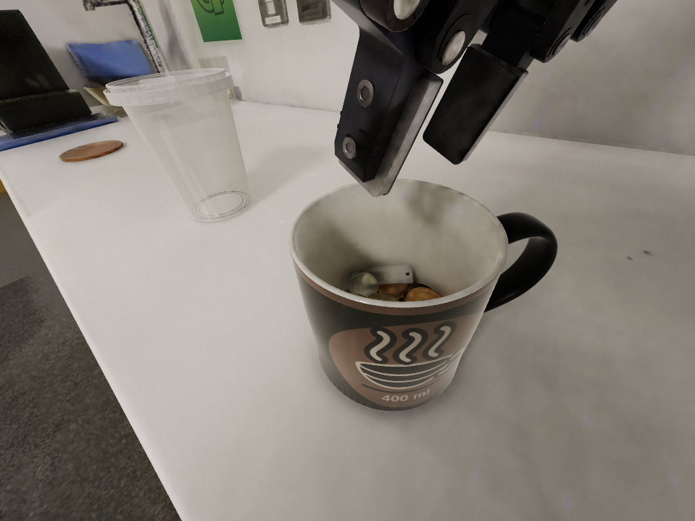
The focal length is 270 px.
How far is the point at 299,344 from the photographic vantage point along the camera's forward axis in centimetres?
17.5

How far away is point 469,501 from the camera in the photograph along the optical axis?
0.384 feet

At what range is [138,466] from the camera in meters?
0.878

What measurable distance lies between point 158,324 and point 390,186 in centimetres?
19.9

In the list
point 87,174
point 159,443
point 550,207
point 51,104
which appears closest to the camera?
point 159,443

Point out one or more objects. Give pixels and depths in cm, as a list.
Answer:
- clear plastic cup (174, 136): 22.3 cm
- black mug (426, 224): 15.5 cm
- blue mat (5, 140): 62.8 cm
- brown round disc (109, 148): 50.6 cm

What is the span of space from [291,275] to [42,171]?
0.568 meters

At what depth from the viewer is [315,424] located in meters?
0.141

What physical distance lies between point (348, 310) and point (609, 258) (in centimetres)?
24.6

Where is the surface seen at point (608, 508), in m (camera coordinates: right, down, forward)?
(0.105, 0.100, 0.114)

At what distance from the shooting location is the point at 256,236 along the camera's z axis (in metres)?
0.268

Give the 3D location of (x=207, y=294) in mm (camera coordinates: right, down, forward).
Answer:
(-114, 27, 212)

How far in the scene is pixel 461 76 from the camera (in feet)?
0.324

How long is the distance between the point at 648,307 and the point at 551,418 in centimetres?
11.7

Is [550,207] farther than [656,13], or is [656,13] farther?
[656,13]

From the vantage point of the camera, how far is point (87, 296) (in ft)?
0.716

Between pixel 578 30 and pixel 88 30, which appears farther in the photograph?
pixel 88 30

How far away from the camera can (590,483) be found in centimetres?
12.0
